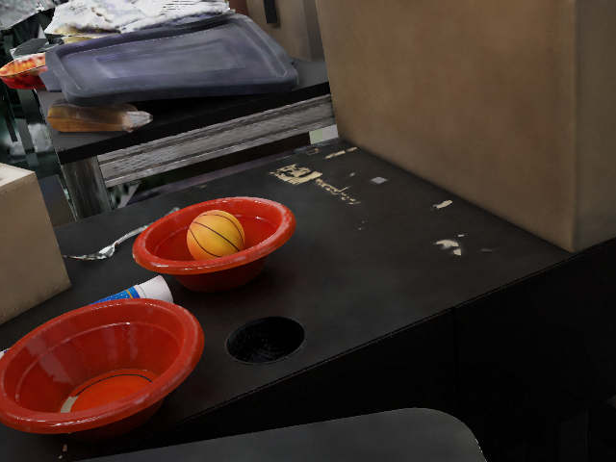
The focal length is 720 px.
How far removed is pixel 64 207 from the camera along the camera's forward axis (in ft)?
4.101

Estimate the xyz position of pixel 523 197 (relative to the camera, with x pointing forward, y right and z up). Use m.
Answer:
(0.764, 0.225, 0.035)

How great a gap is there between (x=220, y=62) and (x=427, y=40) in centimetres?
42.4

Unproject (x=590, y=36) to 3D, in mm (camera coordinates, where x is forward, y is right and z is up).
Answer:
(637, 246, 170)

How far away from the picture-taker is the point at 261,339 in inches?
27.58

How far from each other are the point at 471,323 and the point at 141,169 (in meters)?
0.573

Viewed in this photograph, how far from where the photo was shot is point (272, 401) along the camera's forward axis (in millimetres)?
603

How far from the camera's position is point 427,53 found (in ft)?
2.756

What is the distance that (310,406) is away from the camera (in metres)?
0.624

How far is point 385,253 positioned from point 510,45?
243 millimetres

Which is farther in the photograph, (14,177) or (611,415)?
(611,415)

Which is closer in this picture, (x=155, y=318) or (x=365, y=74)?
(x=155, y=318)

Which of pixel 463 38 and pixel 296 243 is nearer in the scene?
pixel 463 38

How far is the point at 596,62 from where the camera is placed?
0.650m

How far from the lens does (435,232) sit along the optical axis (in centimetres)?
80.3

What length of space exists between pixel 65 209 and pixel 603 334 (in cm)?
88.0

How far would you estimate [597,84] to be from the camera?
65.9 cm
